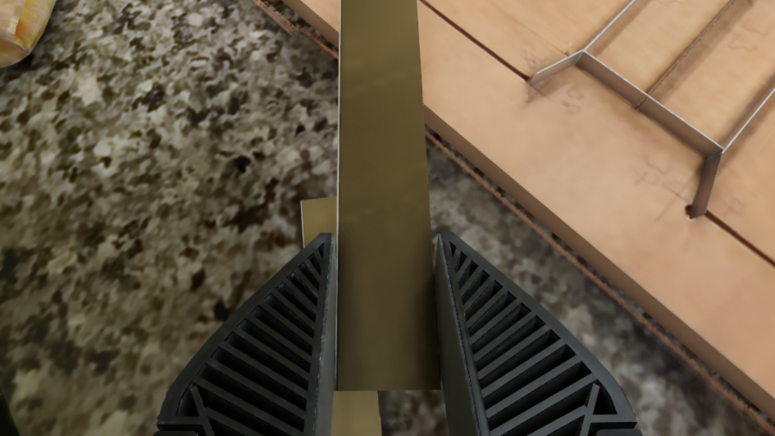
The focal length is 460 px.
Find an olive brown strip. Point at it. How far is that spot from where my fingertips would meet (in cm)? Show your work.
Where the fingertips would meet: at (385, 274), depth ~ 11.2 cm
Olive brown strip: at (384, 191), depth ~ 11.9 cm
Forward = object depth - fingertip depth = 11.9 - 11.2 = 0.7 cm
Right of the fingertips ~ 0.0 cm
Down from the fingertips ~ -2.0 cm
Total distance = sqrt(forward**2 + right**2 + down**2) = sqrt(0.7**2 + 0.0**2 + (-2.0)**2) = 2.1 cm
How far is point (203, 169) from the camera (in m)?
0.206
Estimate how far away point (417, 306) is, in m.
0.109
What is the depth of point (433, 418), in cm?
16.6
